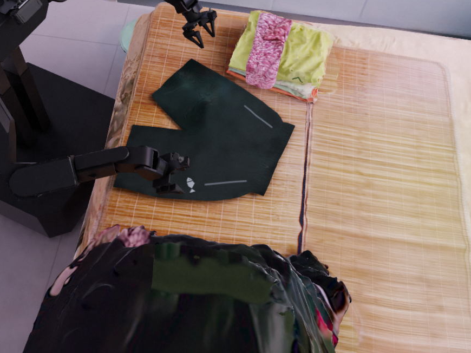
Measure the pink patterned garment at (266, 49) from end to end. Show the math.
Real size ≈ 29.7 cm
Edges: (256, 86), (276, 15)
Size in the image = √((276 - 256)² + (86 - 15)²) = 74 px
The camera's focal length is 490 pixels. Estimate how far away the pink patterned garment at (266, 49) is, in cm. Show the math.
Depth = focal length · real size / size in the image = 490 · 29.7 / 74 = 196.7 cm
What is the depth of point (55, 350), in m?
1.09
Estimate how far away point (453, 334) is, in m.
1.51
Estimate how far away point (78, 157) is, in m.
1.37
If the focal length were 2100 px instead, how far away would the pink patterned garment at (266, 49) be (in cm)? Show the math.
Depth = focal length · real size / size in the image = 2100 · 29.7 / 74 = 842.8 cm
